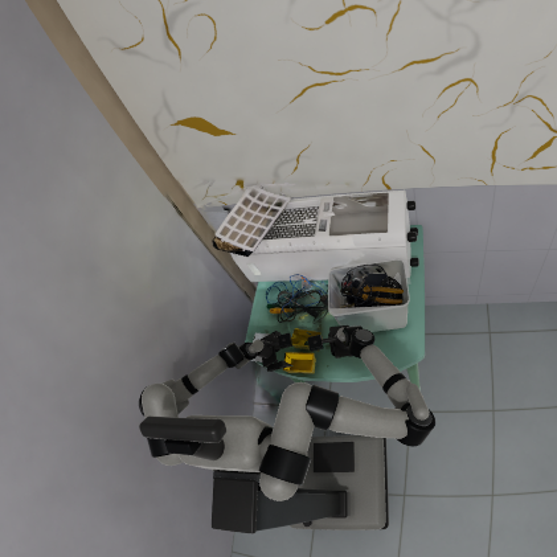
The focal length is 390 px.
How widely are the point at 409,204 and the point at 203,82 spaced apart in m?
0.836

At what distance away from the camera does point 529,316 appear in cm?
186.6

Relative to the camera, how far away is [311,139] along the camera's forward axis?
1.284 metres

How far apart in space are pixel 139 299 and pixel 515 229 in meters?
1.559

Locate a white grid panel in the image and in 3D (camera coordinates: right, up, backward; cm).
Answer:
(241, 229), at (-13.9, 18.1, -143.1)

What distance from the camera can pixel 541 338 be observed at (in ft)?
5.836

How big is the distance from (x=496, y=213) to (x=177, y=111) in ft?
4.265

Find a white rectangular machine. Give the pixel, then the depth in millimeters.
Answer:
(328, 222), 1343 millimeters

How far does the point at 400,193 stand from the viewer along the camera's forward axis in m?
1.307

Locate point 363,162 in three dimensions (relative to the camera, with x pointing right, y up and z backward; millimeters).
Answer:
(299, 421, -1326)

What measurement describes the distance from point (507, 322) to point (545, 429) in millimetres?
654

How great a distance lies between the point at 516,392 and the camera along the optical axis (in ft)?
5.563

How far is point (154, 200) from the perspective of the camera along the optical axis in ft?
4.788

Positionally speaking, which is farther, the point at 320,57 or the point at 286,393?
the point at 320,57

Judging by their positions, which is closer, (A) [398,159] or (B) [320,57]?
(B) [320,57]

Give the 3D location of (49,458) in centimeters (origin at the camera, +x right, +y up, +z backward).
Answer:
(-68.8, -51.7, -92.2)

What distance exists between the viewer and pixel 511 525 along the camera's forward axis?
1360 mm

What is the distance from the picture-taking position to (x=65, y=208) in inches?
41.56

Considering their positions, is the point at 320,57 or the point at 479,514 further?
the point at 479,514
